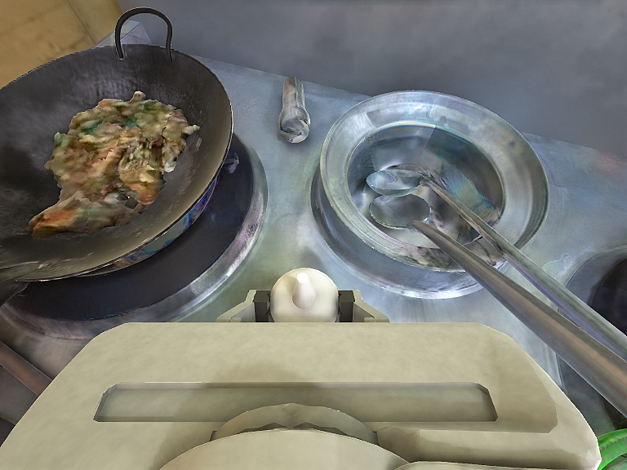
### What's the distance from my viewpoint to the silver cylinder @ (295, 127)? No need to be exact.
Roughly 47 centimeters.

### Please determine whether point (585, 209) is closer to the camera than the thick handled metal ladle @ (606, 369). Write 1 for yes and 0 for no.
0

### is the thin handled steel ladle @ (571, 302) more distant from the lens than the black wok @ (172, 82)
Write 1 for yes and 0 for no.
0

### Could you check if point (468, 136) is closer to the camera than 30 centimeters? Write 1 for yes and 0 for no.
0

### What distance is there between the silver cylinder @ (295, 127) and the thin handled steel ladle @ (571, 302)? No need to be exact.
Roughly 42 centimeters.

